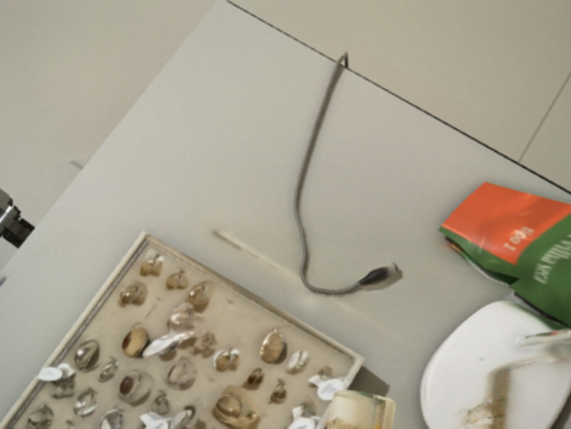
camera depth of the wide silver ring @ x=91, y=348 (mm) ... 531
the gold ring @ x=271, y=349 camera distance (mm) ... 526
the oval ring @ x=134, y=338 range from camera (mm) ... 530
